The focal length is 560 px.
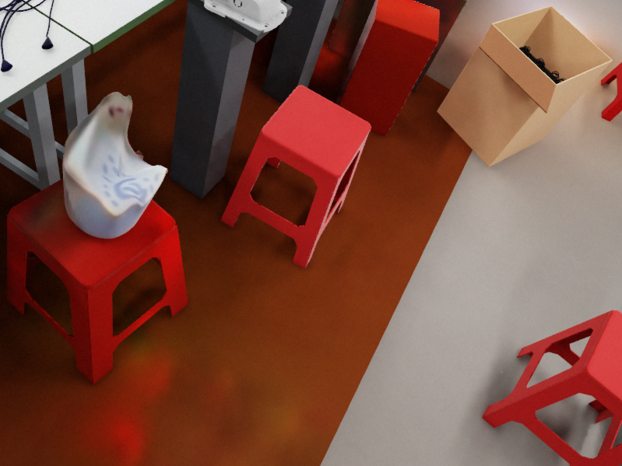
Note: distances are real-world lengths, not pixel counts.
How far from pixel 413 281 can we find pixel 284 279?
1.608 ft

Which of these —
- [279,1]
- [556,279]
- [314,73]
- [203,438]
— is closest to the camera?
[279,1]

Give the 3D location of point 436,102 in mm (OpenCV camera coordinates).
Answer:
(592, -617, 2648)

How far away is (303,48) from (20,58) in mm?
1167

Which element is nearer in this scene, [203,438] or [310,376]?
[203,438]

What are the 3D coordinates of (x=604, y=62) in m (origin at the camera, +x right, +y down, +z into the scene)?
(1.232, -0.715, 2.353)

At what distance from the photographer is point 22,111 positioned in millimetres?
1978

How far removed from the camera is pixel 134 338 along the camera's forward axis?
1.646 meters

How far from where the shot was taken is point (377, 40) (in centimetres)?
205.0

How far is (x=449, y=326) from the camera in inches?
77.92

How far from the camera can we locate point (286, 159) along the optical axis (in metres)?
1.645

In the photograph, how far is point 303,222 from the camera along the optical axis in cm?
204.7

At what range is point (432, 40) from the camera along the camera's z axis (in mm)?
2015

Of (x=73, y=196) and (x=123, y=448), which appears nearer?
(x=73, y=196)

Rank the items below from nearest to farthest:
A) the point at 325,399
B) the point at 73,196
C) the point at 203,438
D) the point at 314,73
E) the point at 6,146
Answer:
the point at 73,196 < the point at 203,438 < the point at 325,399 < the point at 6,146 < the point at 314,73

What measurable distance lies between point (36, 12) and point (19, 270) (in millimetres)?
623

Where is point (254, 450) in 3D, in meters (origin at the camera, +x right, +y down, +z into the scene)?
(-0.160, 0.613, 1.564)

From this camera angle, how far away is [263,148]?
5.435ft

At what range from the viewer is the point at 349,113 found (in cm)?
176.3

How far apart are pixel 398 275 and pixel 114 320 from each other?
38.78 inches

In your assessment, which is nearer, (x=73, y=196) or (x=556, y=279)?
(x=73, y=196)

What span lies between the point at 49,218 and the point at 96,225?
0.482ft

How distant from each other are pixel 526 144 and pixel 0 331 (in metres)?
2.239
